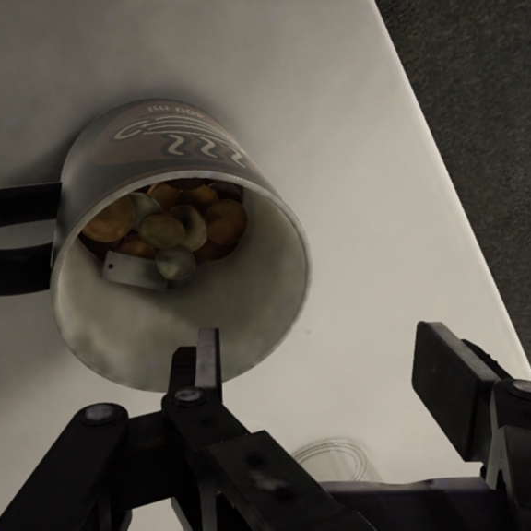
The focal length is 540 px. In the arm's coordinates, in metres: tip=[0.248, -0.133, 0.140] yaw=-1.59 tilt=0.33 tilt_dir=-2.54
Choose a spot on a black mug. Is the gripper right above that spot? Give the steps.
Black mug: pixel (277, 287)
Going straight down, the gripper lands at: (241, 221)
Error right in the image ~ 0.004 m
Error up in the image ~ -0.009 m
Image right, in the arm's axes = (cos(yaw), sin(yaw)) = (cos(-1.59), sin(-1.59)) = (-0.019, -1.000)
Image up, in the arm's axes = (-sin(yaw), cos(yaw)) = (1.000, -0.019)
Move = error right * image right + error up * image up = 0.004 * (-0.019, -1.000) + (-0.009) * (1.000, -0.019) = (-0.009, -0.004) m
New position = tip + move = (0.248, -0.133) + (-0.009, -0.004) = (0.239, -0.137) m
Length of the move = sqrt((-0.009)**2 + (-0.004)**2) = 0.010 m
Lined up (within 0.02 m)? 0.010 < 0.02, so yes
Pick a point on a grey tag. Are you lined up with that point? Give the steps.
Grey tag: pixel (148, 274)
Going straight down, the gripper lands at: (241, 221)
Error right in the image ~ -0.044 m
Error up in the image ~ -0.022 m
Image right, in the arm's axes = (cos(yaw), sin(yaw)) = (cos(-1.59), sin(-1.59)) = (-0.019, -1.000)
Image up, in the arm's axes = (-sin(yaw), cos(yaw)) = (1.000, -0.019)
Move = error right * image right + error up * image up = -0.044 * (-0.019, -1.000) + (-0.022) * (1.000, -0.019) = (-0.021, 0.044) m
New position = tip + move = (0.248, -0.133) + (-0.021, 0.044) = (0.227, -0.089) m
Length of the move = sqrt((-0.021)**2 + 0.044**2) = 0.049 m
Lined up (within 0.02 m)? 0.049 >= 0.02, so no
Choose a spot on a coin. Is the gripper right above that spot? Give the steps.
Coin: pixel (192, 227)
Going straight down, the gripper lands at: (241, 221)
Error right in the image ~ -0.022 m
Error up in the image ~ 0.001 m
Image right, in the arm's axes = (cos(yaw), sin(yaw)) = (cos(-1.59), sin(-1.59)) = (-0.019, -1.000)
Image up, in the arm's axes = (-sin(yaw), cos(yaw)) = (1.000, -0.019)
Move = error right * image right + error up * image up = -0.022 * (-0.019, -1.000) + 0.001 * (1.000, -0.019) = (0.001, 0.022) m
New position = tip + move = (0.248, -0.133) + (0.001, 0.022) = (0.249, -0.111) m
Length of the move = sqrt(0.001**2 + 0.022**2) = 0.022 m
Lined up (within 0.02 m)? 0.022 >= 0.02, so no
